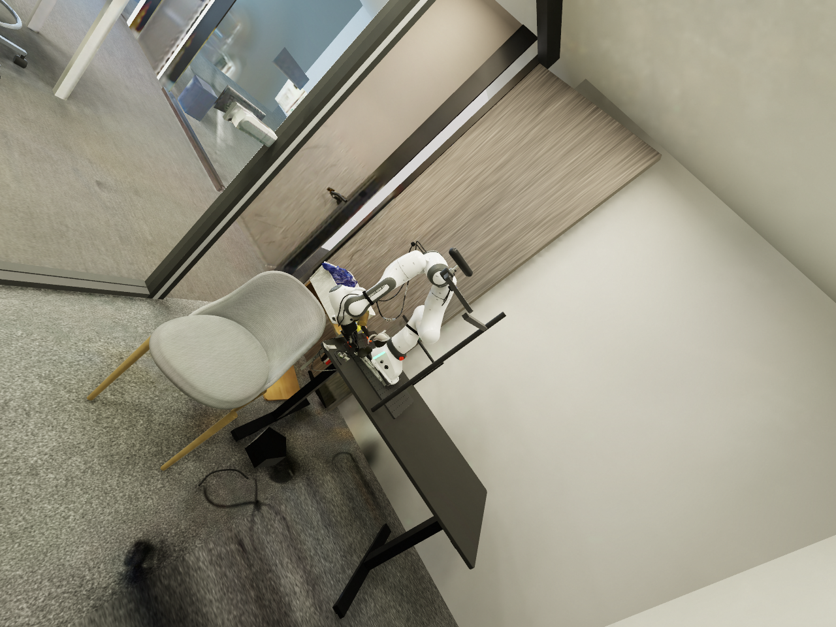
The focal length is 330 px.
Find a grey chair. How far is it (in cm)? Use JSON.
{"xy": [210, 373], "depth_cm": 130.7}
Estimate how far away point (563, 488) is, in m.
2.004
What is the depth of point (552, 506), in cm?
202.0
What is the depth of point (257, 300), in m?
1.643
